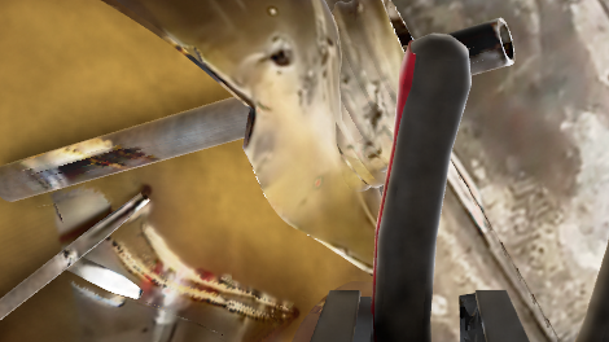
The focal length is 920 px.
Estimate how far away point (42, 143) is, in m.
0.311
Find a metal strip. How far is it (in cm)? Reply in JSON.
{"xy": [80, 169], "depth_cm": 29.3}
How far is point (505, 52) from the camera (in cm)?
24.9
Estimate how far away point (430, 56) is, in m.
0.153
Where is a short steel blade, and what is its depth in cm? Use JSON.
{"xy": [90, 268], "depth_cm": 32.6}
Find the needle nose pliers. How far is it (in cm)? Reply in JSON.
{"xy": [406, 310], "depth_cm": 17.2}
